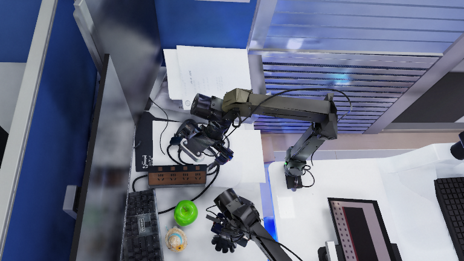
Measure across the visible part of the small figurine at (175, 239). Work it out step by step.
True size: about 7.7 cm
Endpoints: (175, 251), (177, 227)
Size in the image = sqrt((177 - 175)^2 + (251 - 227)^2) = 24 px
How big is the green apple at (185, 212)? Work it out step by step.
True size: about 8.2 cm
Endpoints: (185, 200), (185, 226)
Size in the image = 226 - 200 = 26 px
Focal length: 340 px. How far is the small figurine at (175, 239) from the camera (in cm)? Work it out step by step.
Distance = focal length * true size / size in the image = 340 * 7.7 / 24 = 109.1 cm
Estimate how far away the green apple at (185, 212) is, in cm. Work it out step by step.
Distance = focal length * true size / size in the image = 340 * 8.2 / 26 = 107.2 cm
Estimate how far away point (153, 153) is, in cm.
121.3
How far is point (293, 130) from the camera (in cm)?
211.4
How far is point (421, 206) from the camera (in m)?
1.22
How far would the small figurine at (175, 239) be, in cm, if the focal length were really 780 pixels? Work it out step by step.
Distance = focal length * true size / size in the image = 780 * 7.7 / 24 = 250.2 cm
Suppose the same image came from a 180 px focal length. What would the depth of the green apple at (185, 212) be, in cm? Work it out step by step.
Distance = focal length * true size / size in the image = 180 * 8.2 / 26 = 56.8 cm
